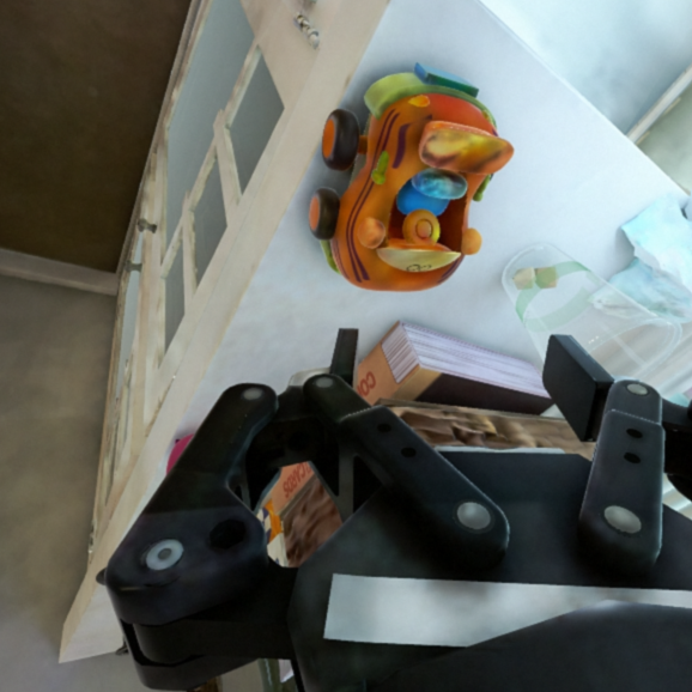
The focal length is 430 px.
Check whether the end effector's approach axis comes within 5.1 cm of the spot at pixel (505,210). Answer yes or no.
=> no
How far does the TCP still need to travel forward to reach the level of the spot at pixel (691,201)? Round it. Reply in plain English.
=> Ignoring sideways offset, the spot at pixel (691,201) is ahead of the fingertips along the tool axis by 22 cm.
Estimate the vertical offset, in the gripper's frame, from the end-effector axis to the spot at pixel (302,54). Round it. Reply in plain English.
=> According to the wrist camera, the spot at pixel (302,54) sits relative to the claw's center line at 14 cm up.
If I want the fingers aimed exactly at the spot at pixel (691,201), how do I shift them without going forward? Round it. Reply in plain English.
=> You point straight at the spot at pixel (691,201) after moving 24 cm right and 3 cm up.
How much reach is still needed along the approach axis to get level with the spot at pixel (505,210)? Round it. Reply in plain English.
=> The forward offset of the spot at pixel (505,210) from the gripper's fingertips along the tool axis is 17 cm.
